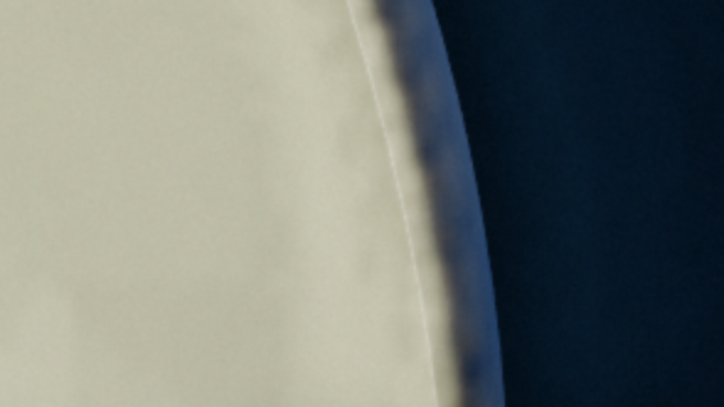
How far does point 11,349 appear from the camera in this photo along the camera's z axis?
0.482ft

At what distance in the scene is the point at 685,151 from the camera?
0.373 ft

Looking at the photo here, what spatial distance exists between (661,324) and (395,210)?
0.019m

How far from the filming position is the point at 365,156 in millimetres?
121

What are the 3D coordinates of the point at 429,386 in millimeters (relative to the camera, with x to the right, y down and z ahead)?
(5, 12, 122)

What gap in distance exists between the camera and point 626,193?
11.7 cm

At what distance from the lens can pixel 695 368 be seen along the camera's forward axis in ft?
0.386

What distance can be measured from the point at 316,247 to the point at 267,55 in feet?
0.046

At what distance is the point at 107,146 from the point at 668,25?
0.045 m

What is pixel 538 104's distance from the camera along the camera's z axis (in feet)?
0.391

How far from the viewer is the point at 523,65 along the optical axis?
0.119 metres

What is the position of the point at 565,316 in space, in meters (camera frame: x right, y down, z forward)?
(0.014, 0.008, 0.123)

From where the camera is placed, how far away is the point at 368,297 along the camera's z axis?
0.408 feet

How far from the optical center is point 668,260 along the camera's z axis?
0.383 feet

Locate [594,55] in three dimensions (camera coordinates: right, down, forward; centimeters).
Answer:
(1.5, -0.9, 11.6)

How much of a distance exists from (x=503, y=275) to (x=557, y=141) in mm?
11

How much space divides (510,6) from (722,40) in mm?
15
